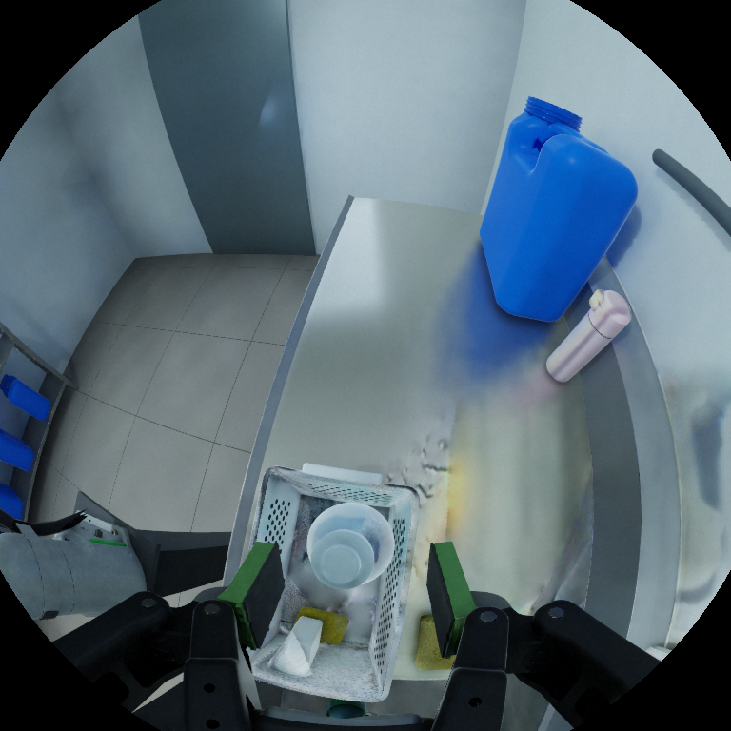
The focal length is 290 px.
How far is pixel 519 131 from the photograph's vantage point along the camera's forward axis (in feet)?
1.220

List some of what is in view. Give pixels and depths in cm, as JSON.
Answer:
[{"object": "pink thermos", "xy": [582, 337], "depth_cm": 36.6}, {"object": "blue container", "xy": [554, 188], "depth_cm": 29.7}, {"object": "white pointed block", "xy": [307, 637], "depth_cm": 21.5}, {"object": "yellow sponge", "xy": [335, 622], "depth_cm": 26.1}]

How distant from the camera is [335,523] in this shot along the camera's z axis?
0.173 m

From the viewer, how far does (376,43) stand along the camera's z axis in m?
0.712

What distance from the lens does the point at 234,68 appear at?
0.790m

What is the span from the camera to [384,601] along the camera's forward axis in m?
0.267

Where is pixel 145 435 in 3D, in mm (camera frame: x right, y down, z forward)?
(-1261, 400, 1282)

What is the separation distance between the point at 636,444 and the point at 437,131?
5.029 feet

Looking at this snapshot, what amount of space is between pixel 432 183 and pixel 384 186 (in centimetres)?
27.9

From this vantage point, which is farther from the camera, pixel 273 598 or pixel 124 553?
pixel 124 553

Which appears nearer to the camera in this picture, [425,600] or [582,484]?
[425,600]

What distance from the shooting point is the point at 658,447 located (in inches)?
9.78

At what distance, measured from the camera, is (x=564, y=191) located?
28.6 cm

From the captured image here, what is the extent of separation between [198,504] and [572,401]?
1.509m

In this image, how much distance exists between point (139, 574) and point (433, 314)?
0.693 metres

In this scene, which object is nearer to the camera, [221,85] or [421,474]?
[421,474]

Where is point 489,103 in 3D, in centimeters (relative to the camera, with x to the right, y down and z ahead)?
(59.6, -125.8, 88.4)

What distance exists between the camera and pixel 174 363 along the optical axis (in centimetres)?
152.0
